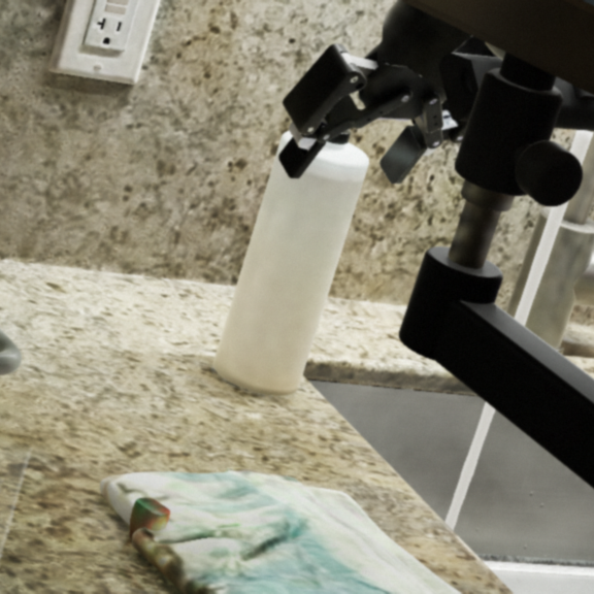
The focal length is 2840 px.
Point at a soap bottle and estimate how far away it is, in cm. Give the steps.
Position in the image: (284, 245)
Edge pixels: (247, 251), (333, 277)
Size in the image = √((333 - 247)² + (277 - 251)²) = 90 px
True size ≈ 6.2 cm
Depth = focal length × true size / size in the image = 2840 × 6.2 / 90 = 195.6 cm
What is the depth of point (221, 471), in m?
1.805
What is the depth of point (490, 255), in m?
2.235
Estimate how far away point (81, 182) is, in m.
2.054
